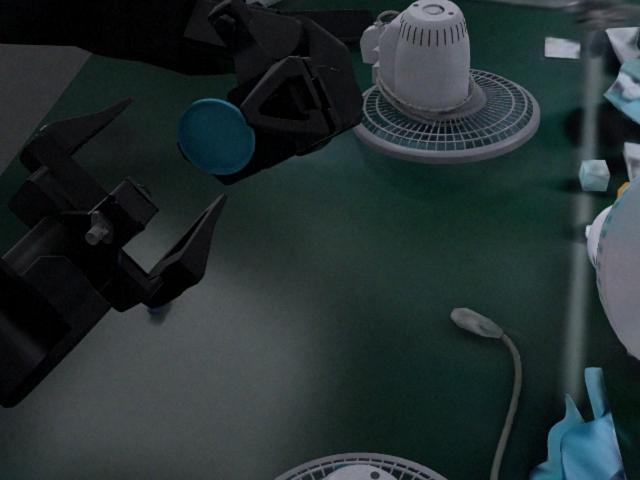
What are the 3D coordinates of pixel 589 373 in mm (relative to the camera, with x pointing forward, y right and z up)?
(784, 229, -114)

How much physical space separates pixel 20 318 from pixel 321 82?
31.3cm

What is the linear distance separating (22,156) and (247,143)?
160 millimetres

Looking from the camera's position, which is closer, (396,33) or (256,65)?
(256,65)

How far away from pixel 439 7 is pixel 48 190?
0.601 metres

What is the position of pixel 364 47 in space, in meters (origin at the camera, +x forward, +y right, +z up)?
(1.123, 0.054, 0.235)

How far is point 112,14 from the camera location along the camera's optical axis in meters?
0.963

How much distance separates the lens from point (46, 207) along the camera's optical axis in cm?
56.0

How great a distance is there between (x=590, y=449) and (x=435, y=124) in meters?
0.434

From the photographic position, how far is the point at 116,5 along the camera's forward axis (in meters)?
0.959

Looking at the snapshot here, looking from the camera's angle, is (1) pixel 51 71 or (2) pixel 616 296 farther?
(1) pixel 51 71

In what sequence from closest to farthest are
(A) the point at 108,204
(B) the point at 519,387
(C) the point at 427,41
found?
(A) the point at 108,204 < (B) the point at 519,387 < (C) the point at 427,41

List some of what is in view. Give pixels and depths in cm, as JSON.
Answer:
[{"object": "blue round cap", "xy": [216, 143], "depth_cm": 67.4}, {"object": "white desk fan", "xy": [423, 44], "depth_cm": 100.2}]

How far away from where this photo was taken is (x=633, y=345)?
2.564 feet

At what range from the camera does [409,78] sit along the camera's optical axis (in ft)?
3.386

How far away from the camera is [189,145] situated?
0.680 m

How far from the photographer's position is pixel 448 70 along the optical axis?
101.7cm

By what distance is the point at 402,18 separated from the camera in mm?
1022
